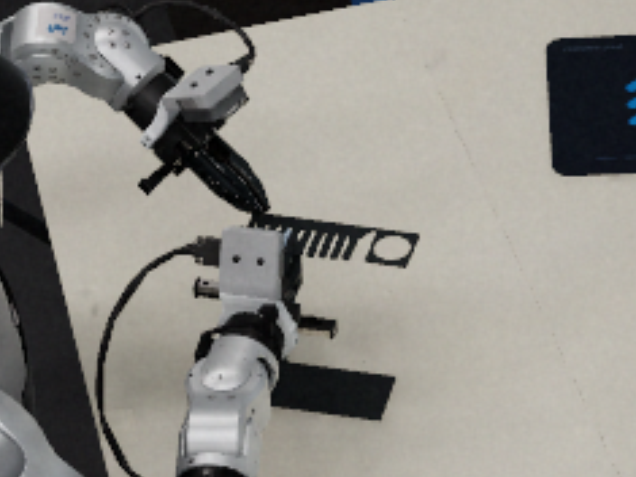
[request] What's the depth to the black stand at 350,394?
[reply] It's about 2.07 m away.
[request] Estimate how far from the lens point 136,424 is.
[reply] Roughly 2.07 m from the viewpoint.
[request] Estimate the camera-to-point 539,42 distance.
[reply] Depth: 2.42 m.
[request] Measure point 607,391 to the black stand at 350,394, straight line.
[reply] Roughly 0.22 m.
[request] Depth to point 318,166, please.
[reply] Looks like 2.30 m.
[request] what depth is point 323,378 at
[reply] Around 2.08 m.
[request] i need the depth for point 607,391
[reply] The depth is 2.04 m.
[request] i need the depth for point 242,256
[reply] It's about 1.86 m away.
